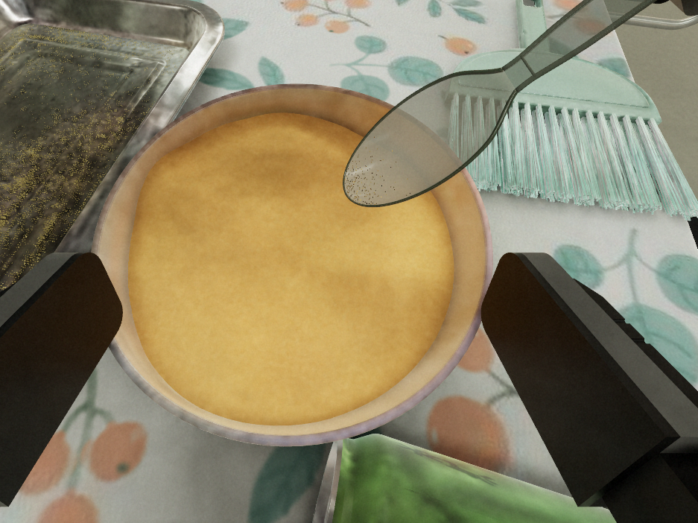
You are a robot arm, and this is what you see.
remaining TCP advance to the grey spoon? Tell me briefly.
Roughly 3.1 cm ahead of the tips.
Point (340, 232), point (35, 111): which is nearer to the fingertips? Answer in a sentence.
Pretty sure it's point (340, 232).
left or right of the gripper, the grey spoon? Answer in a sentence.
It's right for the grey spoon.
